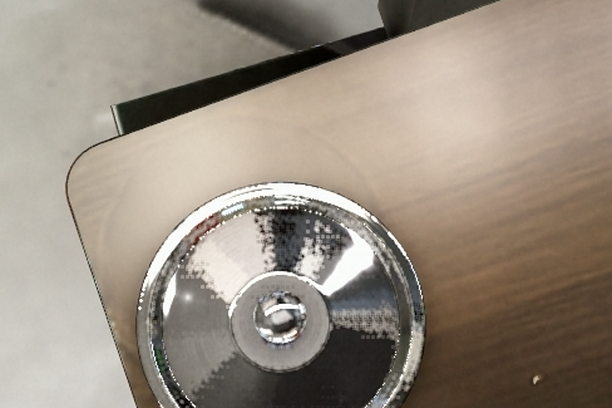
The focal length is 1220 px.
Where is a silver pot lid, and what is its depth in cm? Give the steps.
Pixel: (266, 283)
Opposite edges: (137, 310), (425, 310)
Size in the image = 425 - 137 = 288 px
True size ≈ 9.8 cm
Depth = focal length · true size / size in the image = 1220 · 9.8 / 288 = 41.5 cm
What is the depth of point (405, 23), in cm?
104.6
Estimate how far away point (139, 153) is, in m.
0.434
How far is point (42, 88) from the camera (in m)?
1.206
